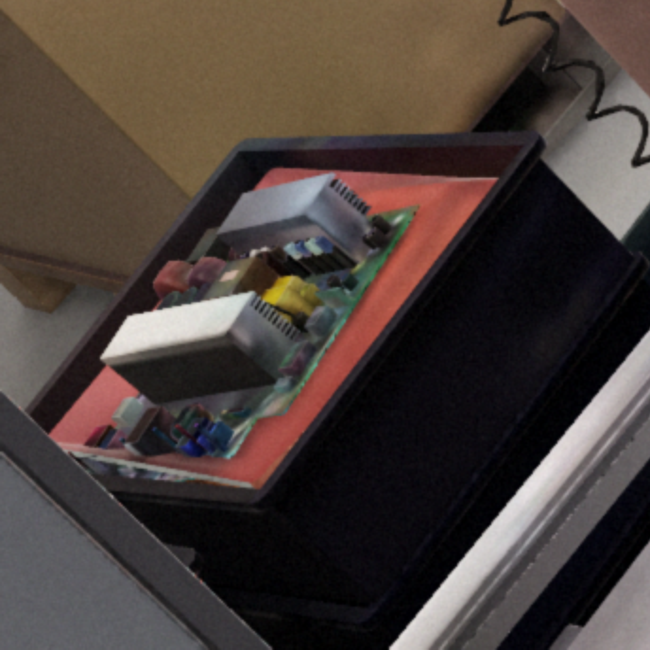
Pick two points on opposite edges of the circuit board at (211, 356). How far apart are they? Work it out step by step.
Actual span ~ 30.2 cm
Opposite edges: (145, 456), (334, 173)
Span in the image = sqrt((334 - 145)**2 + (456 - 173)**2) = 340 px
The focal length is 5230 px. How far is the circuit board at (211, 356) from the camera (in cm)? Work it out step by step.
Depth = focal length * actual span / span in the image = 5230 * 30.2 / 340 = 464.5 cm
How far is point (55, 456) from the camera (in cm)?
259.7
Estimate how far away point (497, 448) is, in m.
4.491
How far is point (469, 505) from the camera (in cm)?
447.5
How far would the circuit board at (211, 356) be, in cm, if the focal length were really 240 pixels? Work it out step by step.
Depth = focal length * actual span / span in the image = 240 * 30.2 / 340 = 21.3 cm
